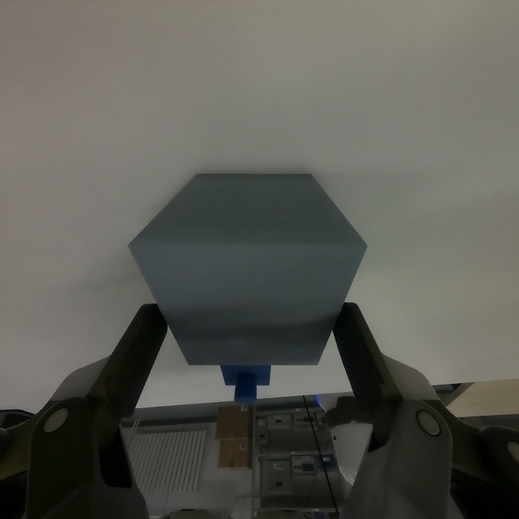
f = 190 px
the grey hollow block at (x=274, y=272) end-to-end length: 118 mm
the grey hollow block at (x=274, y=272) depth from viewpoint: 71 mm
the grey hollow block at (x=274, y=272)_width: 80 mm
